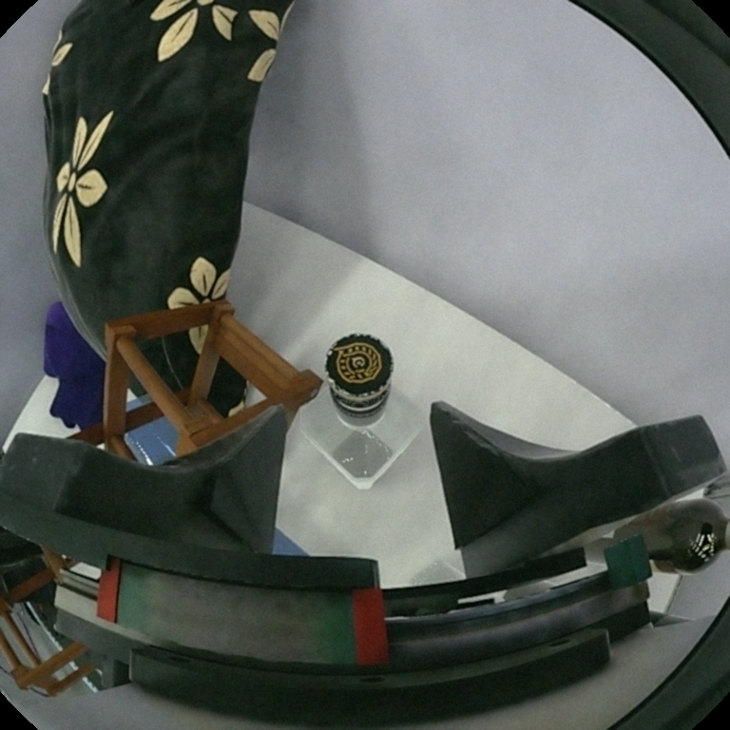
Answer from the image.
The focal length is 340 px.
Could you estimate how far the brown wooden wine rack at pixel (x=278, y=390) is from the camera?

about 27 cm

How far is the brown wooden wine rack at pixel (x=278, y=390) located from the surface at (x=598, y=100)?

about 37 cm

Looking at this photo, is the surface at (x=363, y=204) or the clear liquor bottle at pixel (x=337, y=433) farther from where the picture was taken?

the surface at (x=363, y=204)

Estimate the distance from the camera to the surface at (x=105, y=141).

about 18 cm

